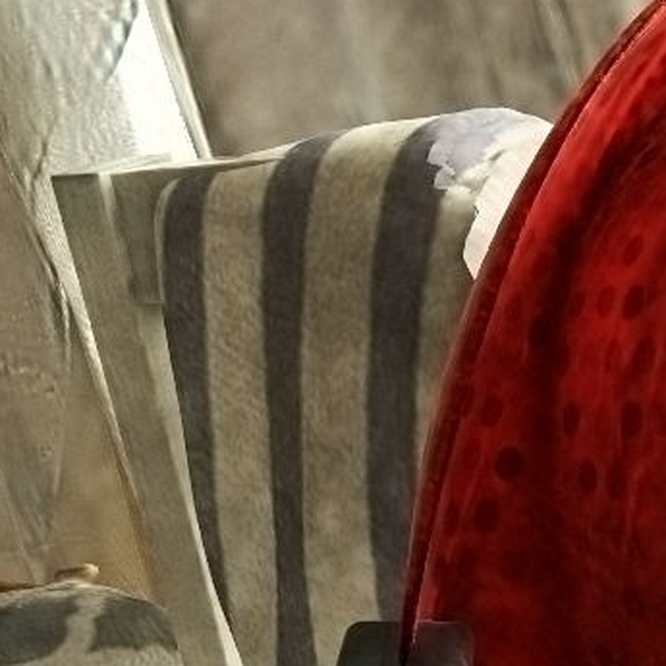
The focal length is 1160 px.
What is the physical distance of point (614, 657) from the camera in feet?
0.463

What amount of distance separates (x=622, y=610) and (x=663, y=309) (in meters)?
0.037

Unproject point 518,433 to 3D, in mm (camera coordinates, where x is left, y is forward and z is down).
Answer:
(-25, 155, 14)

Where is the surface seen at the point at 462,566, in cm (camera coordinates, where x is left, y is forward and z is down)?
(-1.7, 15.0, 3.0)

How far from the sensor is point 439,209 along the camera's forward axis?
262 mm

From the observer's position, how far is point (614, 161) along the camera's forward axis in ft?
0.529

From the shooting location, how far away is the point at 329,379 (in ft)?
0.969

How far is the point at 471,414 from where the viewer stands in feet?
0.492

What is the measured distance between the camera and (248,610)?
0.353 meters

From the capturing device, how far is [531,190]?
12.5cm

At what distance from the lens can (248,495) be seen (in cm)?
34.3

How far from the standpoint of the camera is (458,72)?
83.6 cm

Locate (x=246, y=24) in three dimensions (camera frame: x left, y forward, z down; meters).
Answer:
(0.067, 0.905, -0.241)

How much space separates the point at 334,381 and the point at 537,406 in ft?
0.460
